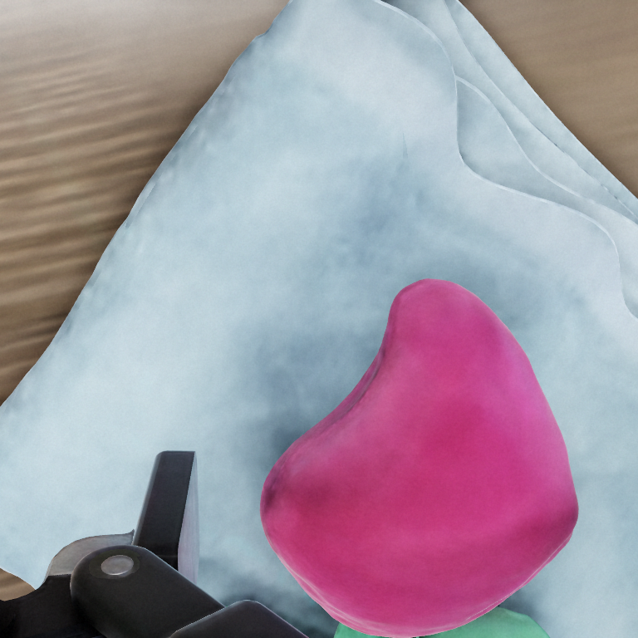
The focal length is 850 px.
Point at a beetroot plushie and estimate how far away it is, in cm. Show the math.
Position in the image: (474, 503)
Endpoints: (279, 458), (569, 458)
Apparent size = 569 - 279 = 290 px
Actual size ≈ 5.5 cm
Distance = focal length · actual size / apparent size = 850 · 5.5 / 290 = 16.1 cm
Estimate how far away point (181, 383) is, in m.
0.183
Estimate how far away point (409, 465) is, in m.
0.153
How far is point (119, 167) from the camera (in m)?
0.203
